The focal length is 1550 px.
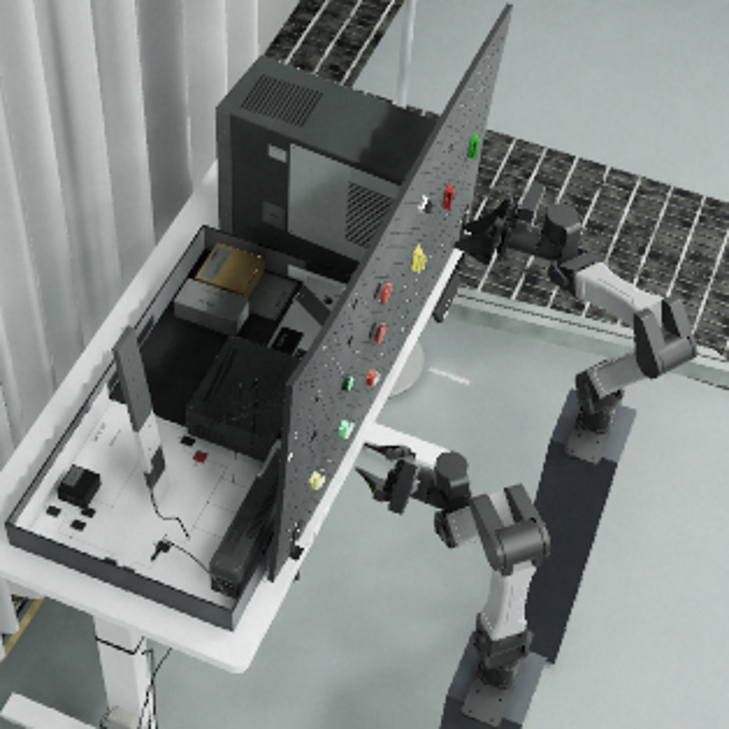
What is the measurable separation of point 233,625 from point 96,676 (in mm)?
993

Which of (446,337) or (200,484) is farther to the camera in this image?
(446,337)

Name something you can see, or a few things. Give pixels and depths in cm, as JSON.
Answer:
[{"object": "grey adapter", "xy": [189, 307], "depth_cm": 315.5}, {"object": "small carton", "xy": [231, 268], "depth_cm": 323.0}]

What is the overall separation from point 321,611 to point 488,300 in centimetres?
105.7

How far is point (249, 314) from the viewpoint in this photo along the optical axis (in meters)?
3.212

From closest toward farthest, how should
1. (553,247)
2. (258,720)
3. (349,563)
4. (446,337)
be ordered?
(553,247)
(258,720)
(349,563)
(446,337)

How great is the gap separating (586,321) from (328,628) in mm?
1167

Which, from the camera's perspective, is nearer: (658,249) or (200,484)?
(200,484)

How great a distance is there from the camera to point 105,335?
10.384 ft

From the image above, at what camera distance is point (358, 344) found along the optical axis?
2.698 meters

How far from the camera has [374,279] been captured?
103.37 inches

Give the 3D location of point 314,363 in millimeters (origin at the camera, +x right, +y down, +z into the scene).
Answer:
(-78, -2, 2417)

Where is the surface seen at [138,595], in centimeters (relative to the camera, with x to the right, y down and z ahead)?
(-40.9, 41.8, 279.4)

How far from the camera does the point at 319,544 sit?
3.867 metres

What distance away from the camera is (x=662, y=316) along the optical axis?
2761 millimetres

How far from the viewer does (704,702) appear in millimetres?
3657

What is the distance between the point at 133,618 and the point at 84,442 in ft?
1.312

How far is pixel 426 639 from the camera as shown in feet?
12.200
